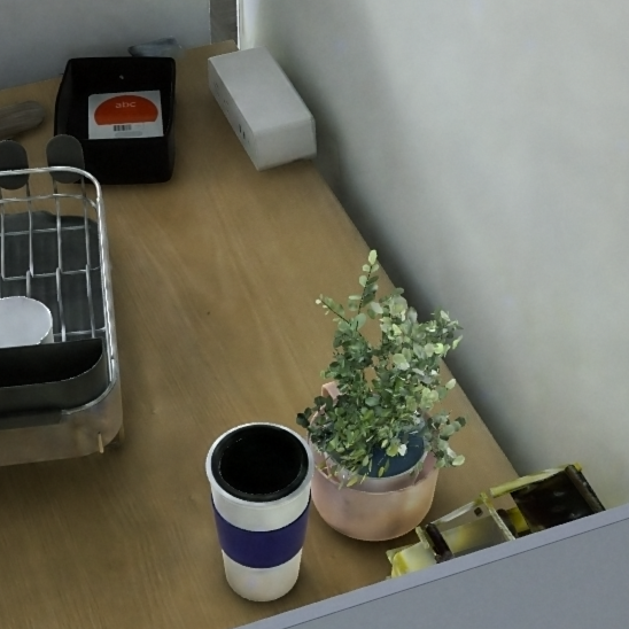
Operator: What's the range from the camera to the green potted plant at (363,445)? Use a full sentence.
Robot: Looking through the camera, the green potted plant at (363,445) is about 113 cm away.
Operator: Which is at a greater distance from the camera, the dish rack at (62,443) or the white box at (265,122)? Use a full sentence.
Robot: Comparing how far the dish rack at (62,443) and the white box at (265,122) are from the camera, the farther is the white box.
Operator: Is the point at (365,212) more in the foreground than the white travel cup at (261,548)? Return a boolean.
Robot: False
